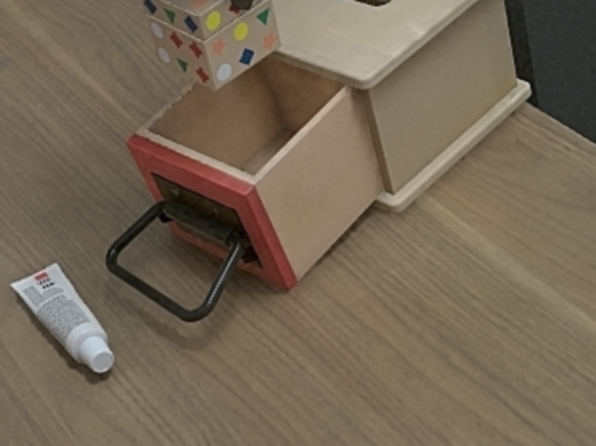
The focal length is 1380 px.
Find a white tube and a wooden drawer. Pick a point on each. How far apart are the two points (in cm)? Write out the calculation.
White tube: pixel (40, 291), depth ≈ 91.5 cm
Wooden drawer: pixel (257, 198), depth ≈ 82.6 cm
Offset across the image ≈ 15.6 cm
Depth offset = 91.5 − 82.6 = 8.9 cm
Total distance = √(offset across the image² + depth offset²) = √(15.6² + 8.9²) = 18.0 cm
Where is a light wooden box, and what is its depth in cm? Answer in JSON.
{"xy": [420, 84], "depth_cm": 88.8}
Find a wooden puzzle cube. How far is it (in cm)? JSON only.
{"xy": [185, 0], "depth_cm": 81.0}
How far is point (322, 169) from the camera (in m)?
0.860
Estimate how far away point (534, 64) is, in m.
1.409
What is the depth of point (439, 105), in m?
0.909
